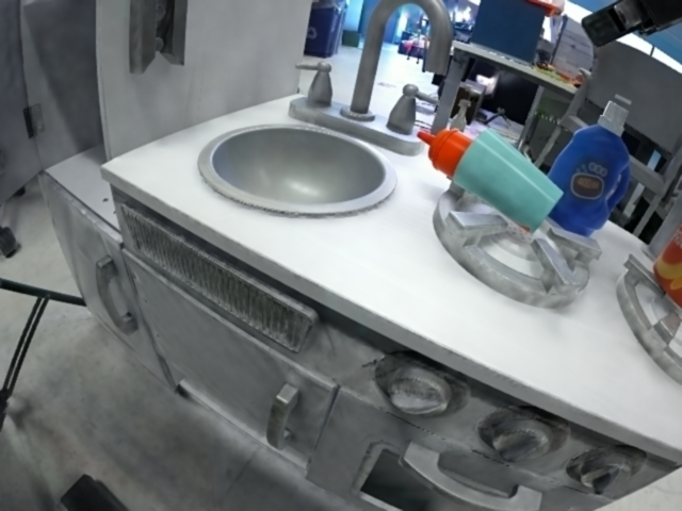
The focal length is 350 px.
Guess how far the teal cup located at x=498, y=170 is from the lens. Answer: 201 mm
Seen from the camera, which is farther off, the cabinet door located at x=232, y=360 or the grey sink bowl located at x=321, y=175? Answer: the grey sink bowl
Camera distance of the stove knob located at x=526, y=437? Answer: 160 mm
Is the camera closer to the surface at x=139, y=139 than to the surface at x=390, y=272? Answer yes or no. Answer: no
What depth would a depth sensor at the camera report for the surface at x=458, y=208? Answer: 264 mm
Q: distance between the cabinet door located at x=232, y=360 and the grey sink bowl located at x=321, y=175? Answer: 198 mm
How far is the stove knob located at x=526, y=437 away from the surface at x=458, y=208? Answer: 176 mm
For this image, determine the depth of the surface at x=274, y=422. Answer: 256 mm
